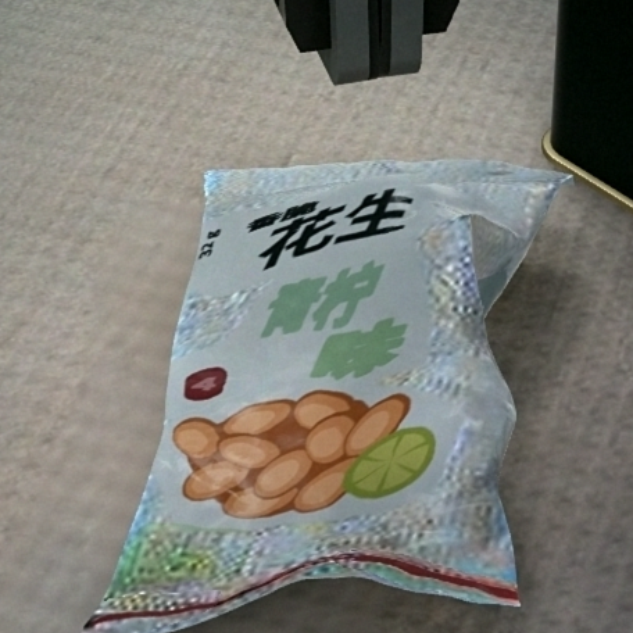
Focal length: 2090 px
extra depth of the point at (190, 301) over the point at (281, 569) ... 10 cm.
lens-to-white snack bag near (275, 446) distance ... 53 cm.
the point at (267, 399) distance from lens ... 55 cm.
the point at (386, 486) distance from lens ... 51 cm.
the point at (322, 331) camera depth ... 56 cm.
